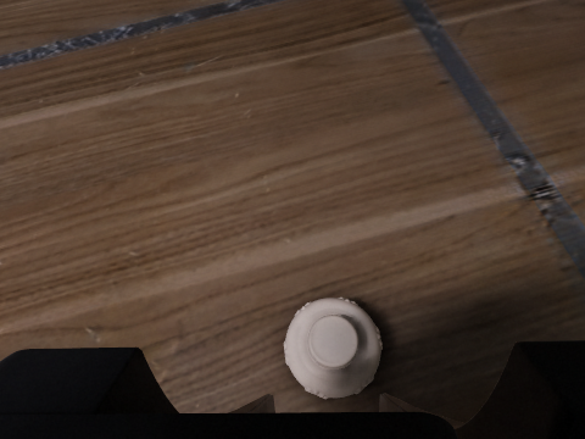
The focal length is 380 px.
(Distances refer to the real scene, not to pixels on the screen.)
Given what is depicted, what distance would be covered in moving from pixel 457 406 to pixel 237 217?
17.0 cm

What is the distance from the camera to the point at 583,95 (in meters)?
0.280

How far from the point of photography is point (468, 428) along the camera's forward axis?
65 millimetres

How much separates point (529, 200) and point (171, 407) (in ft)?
0.842

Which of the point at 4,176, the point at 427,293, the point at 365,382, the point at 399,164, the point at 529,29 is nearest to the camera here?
the point at 365,382

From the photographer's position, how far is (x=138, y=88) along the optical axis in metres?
0.322

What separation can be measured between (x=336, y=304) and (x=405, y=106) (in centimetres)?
16.9

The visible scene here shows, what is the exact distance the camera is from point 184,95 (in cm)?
31.3

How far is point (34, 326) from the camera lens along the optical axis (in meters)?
0.233

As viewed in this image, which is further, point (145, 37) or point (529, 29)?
point (145, 37)

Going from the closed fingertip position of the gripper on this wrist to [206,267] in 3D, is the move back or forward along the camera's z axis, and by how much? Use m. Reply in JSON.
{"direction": "forward", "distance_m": 0.091}

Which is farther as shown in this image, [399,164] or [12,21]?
[12,21]

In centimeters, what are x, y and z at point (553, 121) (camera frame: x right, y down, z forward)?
(19.2, -7.2, 27.1)

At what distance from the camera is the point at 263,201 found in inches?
10.25

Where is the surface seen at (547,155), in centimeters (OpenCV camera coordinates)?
(17.8, -4.5, 25.8)

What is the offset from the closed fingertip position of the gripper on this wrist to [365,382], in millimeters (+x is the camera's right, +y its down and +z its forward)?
(23, 9, 39)

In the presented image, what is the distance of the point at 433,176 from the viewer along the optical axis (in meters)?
0.258

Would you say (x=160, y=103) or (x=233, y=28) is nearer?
(x=160, y=103)

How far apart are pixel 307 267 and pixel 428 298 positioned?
2.92 inches

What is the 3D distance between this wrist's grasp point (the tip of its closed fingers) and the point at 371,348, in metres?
0.052

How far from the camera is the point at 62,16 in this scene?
1.237 feet

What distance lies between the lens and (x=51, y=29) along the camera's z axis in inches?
14.50

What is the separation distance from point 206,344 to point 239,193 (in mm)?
103

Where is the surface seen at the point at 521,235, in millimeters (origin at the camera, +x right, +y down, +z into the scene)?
(144, 10, 233)

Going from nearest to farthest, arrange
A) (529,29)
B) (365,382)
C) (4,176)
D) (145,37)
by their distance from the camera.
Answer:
(365,382), (4,176), (529,29), (145,37)

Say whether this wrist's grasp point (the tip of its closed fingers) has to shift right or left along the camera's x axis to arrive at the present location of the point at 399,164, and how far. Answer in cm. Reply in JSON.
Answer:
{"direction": "right", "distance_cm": 6.2}

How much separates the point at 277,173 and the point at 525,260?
0.170m
